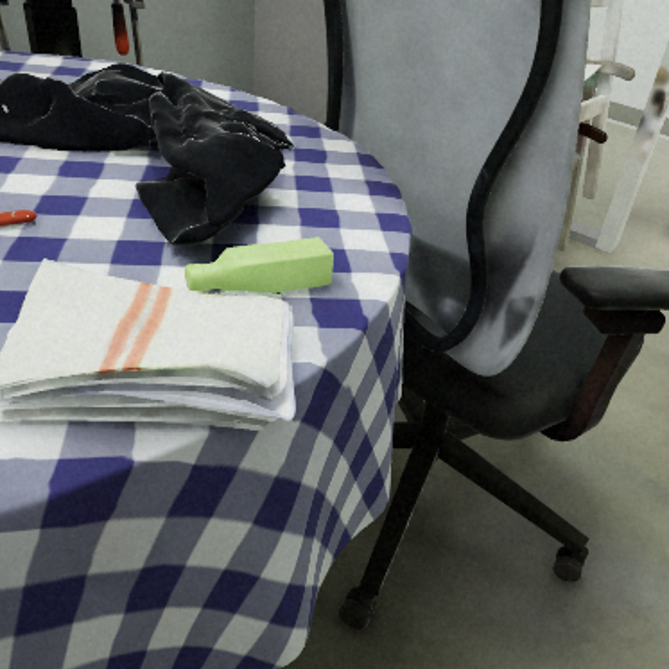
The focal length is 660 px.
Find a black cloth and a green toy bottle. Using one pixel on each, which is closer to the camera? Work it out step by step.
Black cloth: at (61, 117), depth ≈ 72.1 cm
Green toy bottle: at (298, 269), depth ≈ 54.8 cm
Compare the depths: 54.8 < 72.1
Closer to the camera: green toy bottle
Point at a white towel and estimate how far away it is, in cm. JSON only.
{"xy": [208, 361], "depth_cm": 39.2}
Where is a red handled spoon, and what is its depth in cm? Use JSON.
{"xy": [0, 221], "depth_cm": 56.9}
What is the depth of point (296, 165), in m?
0.78
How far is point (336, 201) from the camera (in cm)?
71.6
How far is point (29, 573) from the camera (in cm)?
37.5
